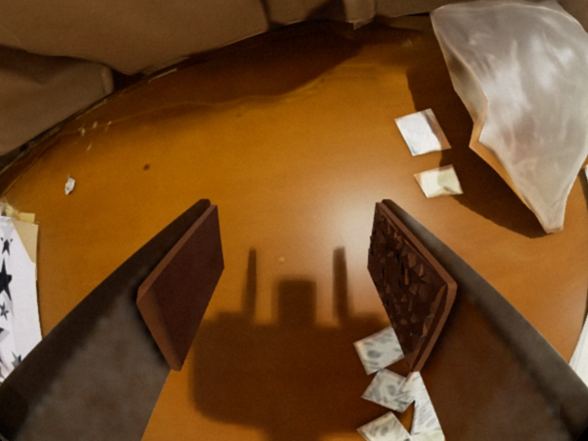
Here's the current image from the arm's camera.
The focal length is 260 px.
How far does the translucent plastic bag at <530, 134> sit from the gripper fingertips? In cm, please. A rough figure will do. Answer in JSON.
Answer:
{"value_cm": 15}
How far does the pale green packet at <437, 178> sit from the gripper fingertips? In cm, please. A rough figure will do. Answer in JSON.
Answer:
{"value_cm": 14}
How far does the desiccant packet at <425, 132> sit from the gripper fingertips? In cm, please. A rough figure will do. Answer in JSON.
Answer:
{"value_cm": 16}
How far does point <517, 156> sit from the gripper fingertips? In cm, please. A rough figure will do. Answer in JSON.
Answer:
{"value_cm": 14}
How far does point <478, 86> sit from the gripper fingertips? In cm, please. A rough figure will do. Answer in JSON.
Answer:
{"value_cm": 14}
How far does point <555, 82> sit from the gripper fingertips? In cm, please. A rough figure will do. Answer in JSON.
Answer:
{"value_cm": 18}
